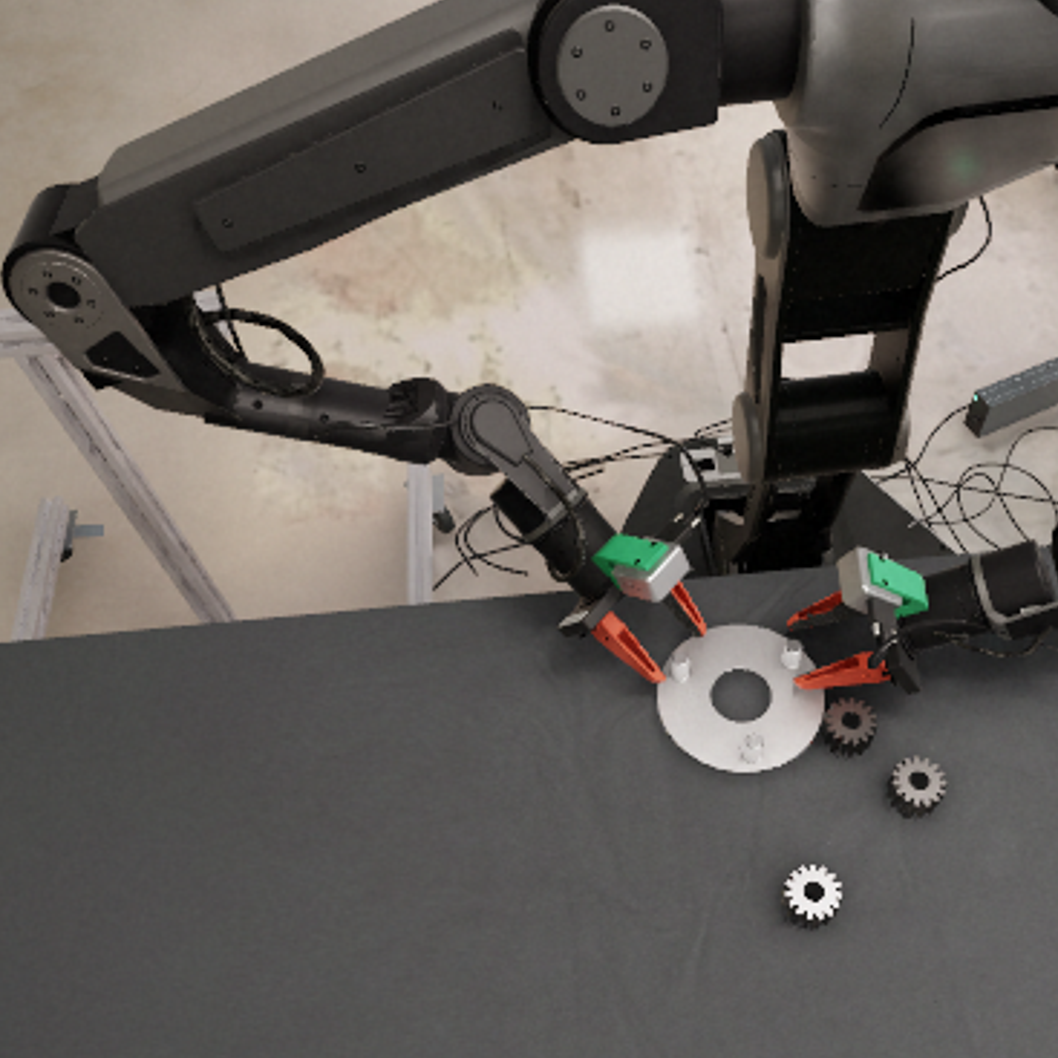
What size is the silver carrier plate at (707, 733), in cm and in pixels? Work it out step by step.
True span ≈ 13.7 cm
Edges: (658, 700), (824, 700)
Span in pixels = 824 - 658 = 166 px
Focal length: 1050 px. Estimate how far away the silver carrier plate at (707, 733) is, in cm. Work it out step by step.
Distance from the camera = focal length × true span / span in pixels = 1050 × 13.7 / 166 = 86.7 cm
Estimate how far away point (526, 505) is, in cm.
78.6
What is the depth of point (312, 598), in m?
2.03
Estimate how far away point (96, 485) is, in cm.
217.9
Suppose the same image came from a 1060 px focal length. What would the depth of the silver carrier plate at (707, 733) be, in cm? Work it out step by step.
Distance from the camera = focal length × true span / span in pixels = 1060 × 13.7 / 166 = 87.5 cm
